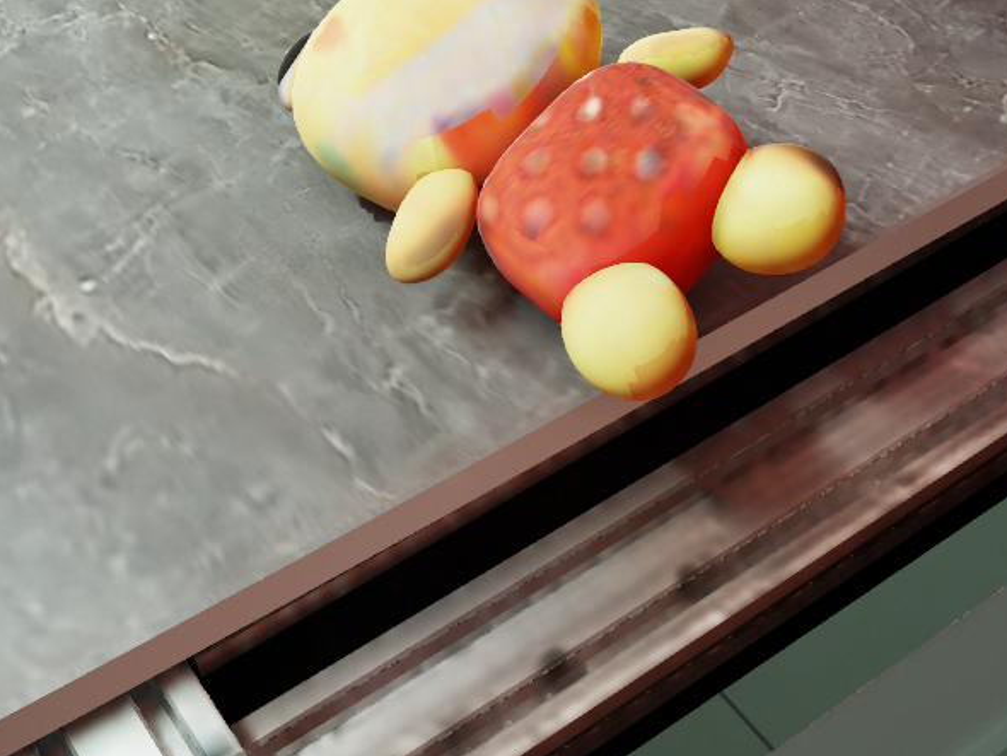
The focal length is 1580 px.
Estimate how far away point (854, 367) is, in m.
0.57
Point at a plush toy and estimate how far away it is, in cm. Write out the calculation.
Position in the image: (630, 181)
Endpoints: (404, 283), (695, 29)
Size in the image = √((695 − 404)² + (283 − 29)²) = 386 px
Physical size ≈ 12.8 cm
Depth = focal length × physical size ÷ size in the image = 1580 × 12.8 ÷ 386 = 52.4 cm
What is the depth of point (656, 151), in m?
0.49
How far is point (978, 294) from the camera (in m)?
0.60
